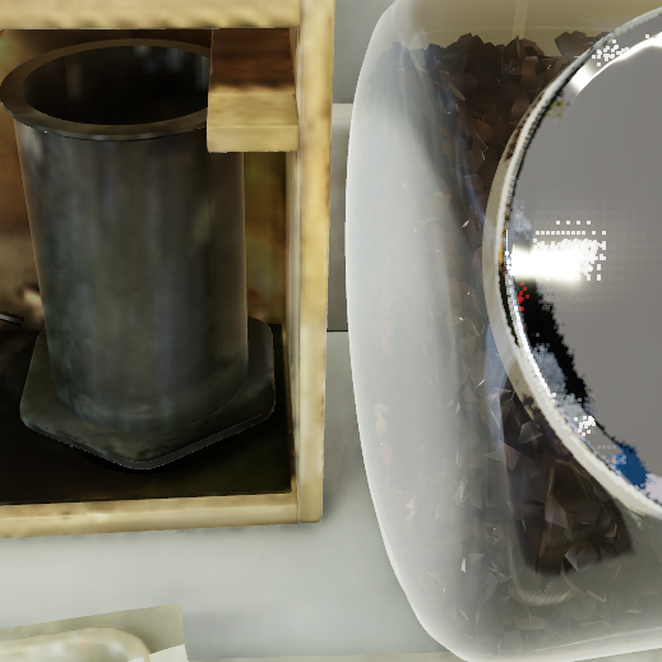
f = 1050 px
[request] What is the distance between the camera and the jar located at (x=527, y=523)? No need to be exact. Use a full sentence.
[reply] The depth of the jar located at (x=527, y=523) is 24 centimeters.
[request] What is the distance between the camera and the dark grey cylinder located at (x=135, y=382)? No need to be exact. Use a full sentence.
[reply] The depth of the dark grey cylinder located at (x=135, y=382) is 35 centimeters.
[request] What is the distance between the camera and the surface at (x=611, y=95)? No need to be exact. Use a full sentence.
[reply] The depth of the surface at (x=611, y=95) is 23 centimeters.
[request] What is the distance between the camera and the surface at (x=600, y=351)? No need to be exact. Use a full sentence.
[reply] The depth of the surface at (x=600, y=351) is 23 centimeters.
[request] What is the distance between the camera and the surface at (x=75, y=542)? No need to be exact. Use a full sentence.
[reply] The depth of the surface at (x=75, y=542) is 37 centimeters.
[request] What is the distance between the camera and the surface at (x=648, y=657)? No need to be exact. Use a full sentence.
[reply] The depth of the surface at (x=648, y=657) is 33 centimeters.
[request] the depth at the surface at (x=329, y=642)? No need to be exact. Use a full sentence.
[reply] The surface at (x=329, y=642) sits 34 centimeters from the camera.
